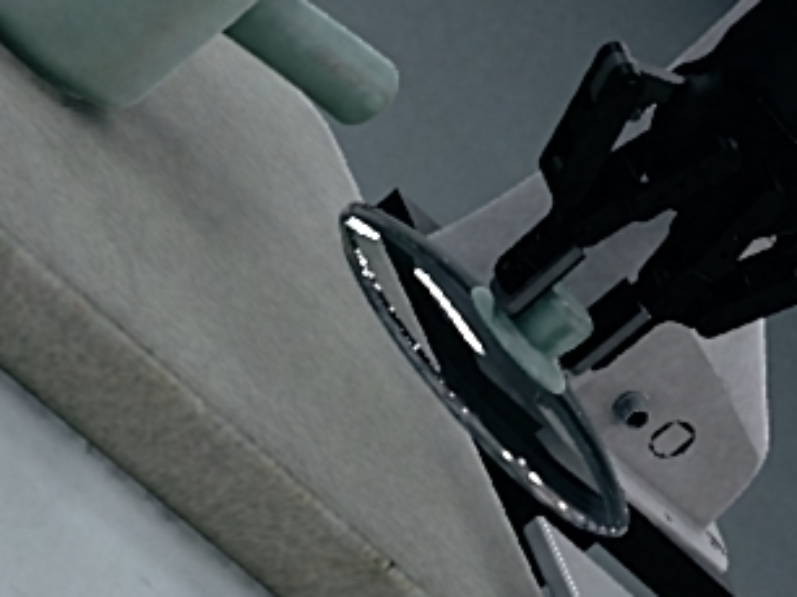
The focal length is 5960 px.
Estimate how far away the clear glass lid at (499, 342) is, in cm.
224.1
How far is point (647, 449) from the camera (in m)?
2.882
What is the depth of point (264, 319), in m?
2.439
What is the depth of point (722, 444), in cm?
289.4
